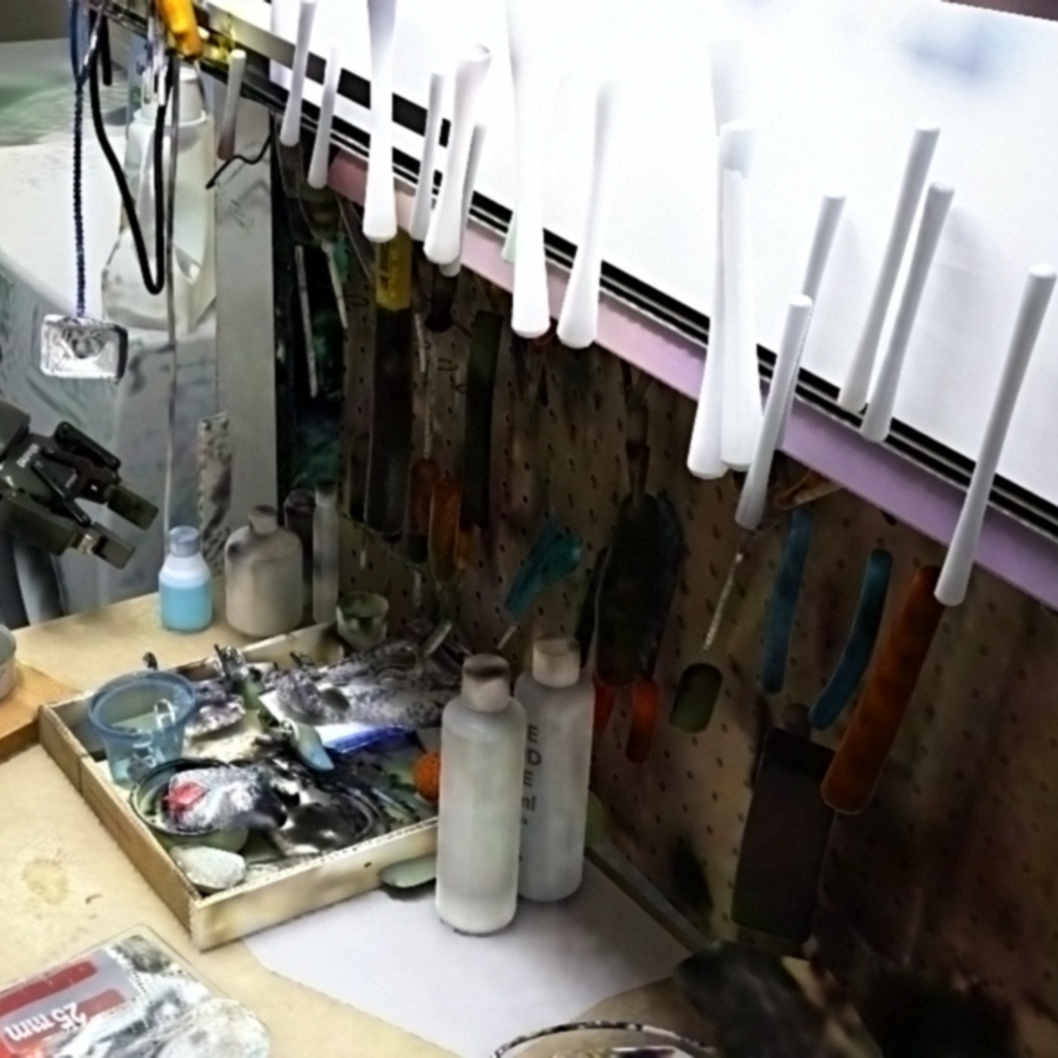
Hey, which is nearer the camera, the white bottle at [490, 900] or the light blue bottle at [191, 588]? the white bottle
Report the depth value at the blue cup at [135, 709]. around 4.6 feet
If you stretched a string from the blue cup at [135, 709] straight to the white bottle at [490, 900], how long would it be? around 1.0 feet
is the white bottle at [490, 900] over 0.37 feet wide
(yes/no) no
